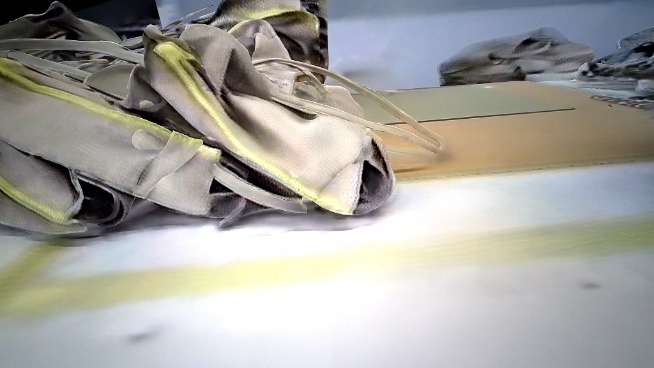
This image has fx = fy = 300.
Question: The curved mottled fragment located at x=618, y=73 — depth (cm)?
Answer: 80.2 cm

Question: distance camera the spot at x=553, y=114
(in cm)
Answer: 59.4 cm

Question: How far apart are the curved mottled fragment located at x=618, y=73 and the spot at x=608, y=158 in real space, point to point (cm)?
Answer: 64.7 cm

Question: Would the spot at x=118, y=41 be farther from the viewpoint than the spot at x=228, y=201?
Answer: Yes

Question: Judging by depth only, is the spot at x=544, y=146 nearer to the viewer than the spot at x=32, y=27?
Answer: Yes

